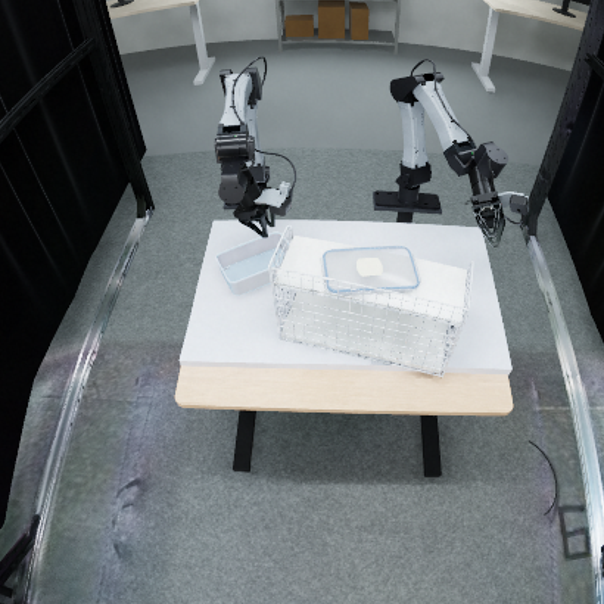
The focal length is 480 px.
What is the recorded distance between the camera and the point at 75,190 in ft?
5.84

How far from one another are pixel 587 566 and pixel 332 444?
3.435ft

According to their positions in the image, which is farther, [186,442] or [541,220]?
[541,220]

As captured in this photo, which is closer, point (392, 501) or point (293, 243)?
point (293, 243)

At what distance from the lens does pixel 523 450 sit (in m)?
1.57

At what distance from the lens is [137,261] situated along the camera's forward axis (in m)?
2.23

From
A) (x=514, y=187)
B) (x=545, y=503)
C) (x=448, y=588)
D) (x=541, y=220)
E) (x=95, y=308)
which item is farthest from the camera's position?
(x=514, y=187)

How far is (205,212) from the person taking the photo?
2437 mm

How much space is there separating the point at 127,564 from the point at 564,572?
59.71 inches

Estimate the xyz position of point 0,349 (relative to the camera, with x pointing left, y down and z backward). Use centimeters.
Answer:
(99.2, 12.3, -134.6)

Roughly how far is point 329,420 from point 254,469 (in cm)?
32.4

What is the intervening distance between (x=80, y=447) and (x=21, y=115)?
48.12 inches

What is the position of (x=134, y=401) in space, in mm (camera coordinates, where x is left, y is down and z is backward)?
(654, 375, -1744)

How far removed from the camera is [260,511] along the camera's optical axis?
146.3cm

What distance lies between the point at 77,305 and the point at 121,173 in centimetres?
69.6

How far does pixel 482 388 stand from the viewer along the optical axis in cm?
105.2

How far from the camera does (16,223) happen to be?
1402mm

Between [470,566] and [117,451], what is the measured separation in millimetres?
1326

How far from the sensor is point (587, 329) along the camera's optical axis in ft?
6.28

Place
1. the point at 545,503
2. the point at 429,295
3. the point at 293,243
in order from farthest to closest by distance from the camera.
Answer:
the point at 545,503 > the point at 293,243 > the point at 429,295

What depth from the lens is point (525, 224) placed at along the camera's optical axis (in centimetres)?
227.7

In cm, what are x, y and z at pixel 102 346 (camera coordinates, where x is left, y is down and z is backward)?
(85.8, 17.4, -191.7)

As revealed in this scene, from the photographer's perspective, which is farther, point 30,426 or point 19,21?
point 30,426
